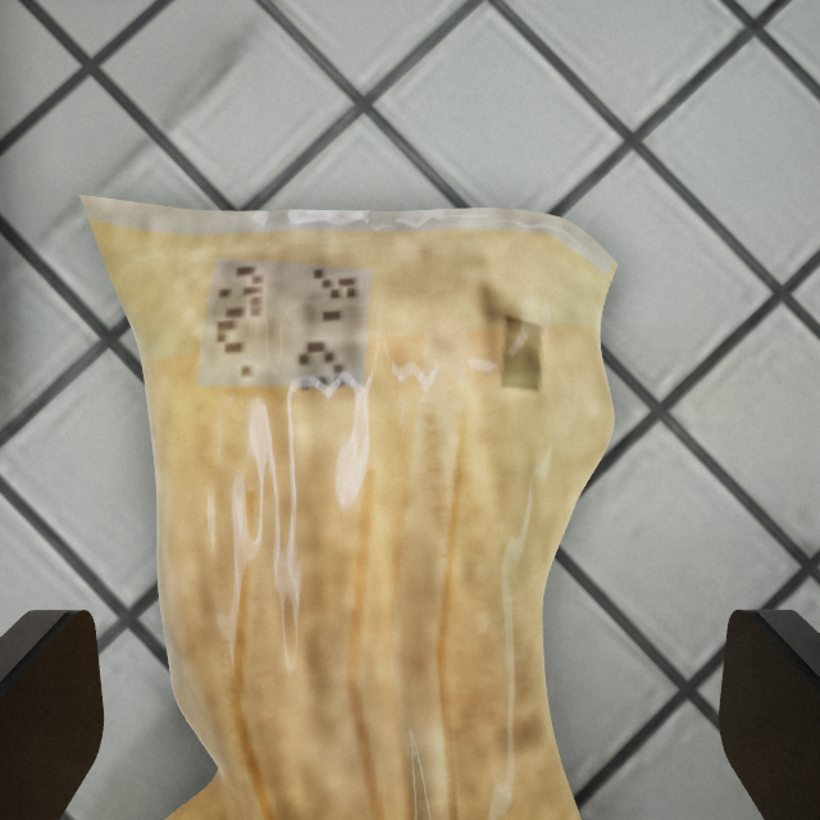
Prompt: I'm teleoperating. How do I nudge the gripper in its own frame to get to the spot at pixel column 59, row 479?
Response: 7.6 cm left, then 0.7 cm up, then 5.7 cm forward

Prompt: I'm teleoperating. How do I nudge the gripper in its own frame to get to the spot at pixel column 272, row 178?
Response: 3.1 cm left, then 7.1 cm up, then 7.5 cm forward

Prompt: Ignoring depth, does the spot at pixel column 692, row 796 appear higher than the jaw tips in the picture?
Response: no

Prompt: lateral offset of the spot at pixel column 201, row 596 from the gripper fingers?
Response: 3.7 cm left

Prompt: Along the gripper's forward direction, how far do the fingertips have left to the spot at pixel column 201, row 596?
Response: 2.3 cm

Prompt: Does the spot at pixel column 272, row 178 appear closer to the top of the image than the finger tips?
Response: yes

